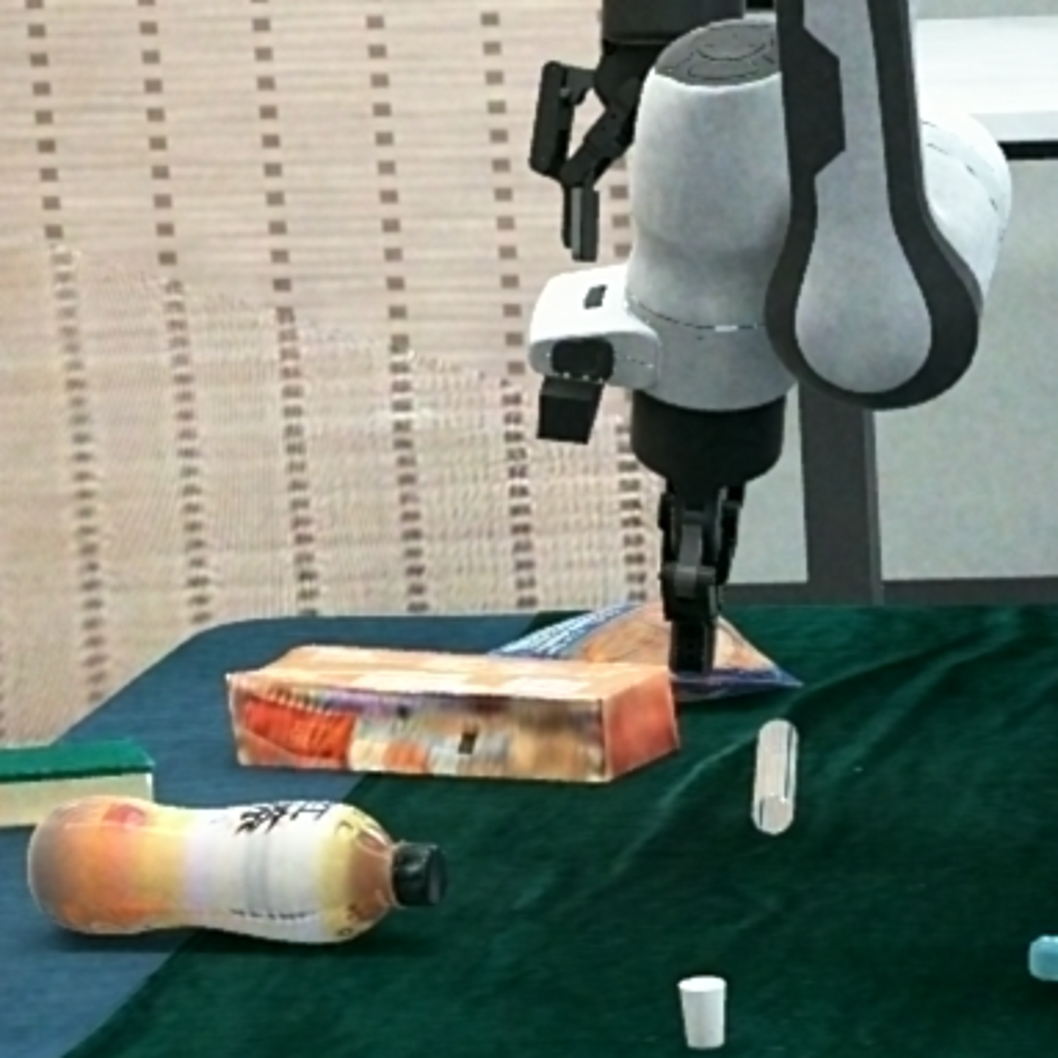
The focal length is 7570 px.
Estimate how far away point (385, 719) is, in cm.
395.4
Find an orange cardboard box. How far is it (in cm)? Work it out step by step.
Location: (305, 700)
Edges: (229, 702), (676, 725)
Span in pixels = √((676 − 229)² + (725 − 702)²) = 448 px
Physical span ≈ 23.7 cm
Distance from the camera = focal length × physical span ÷ span in pixels = 7570 × 23.7 ÷ 448 = 400.5 cm
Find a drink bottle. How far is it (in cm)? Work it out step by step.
Location: (75, 877)
Edges: (27, 864), (391, 873)
Span in pixels = √((391 − 27)² + (873 − 864)²) = 364 px
Physical span ≈ 18.2 cm
Distance from the camera = focal length × physical span ÷ span in pixels = 7570 × 18.2 ÷ 364 = 378.5 cm
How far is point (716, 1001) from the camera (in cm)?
331.4
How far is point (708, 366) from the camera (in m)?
3.608
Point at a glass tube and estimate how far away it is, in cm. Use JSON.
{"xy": [777, 733], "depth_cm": 389.8}
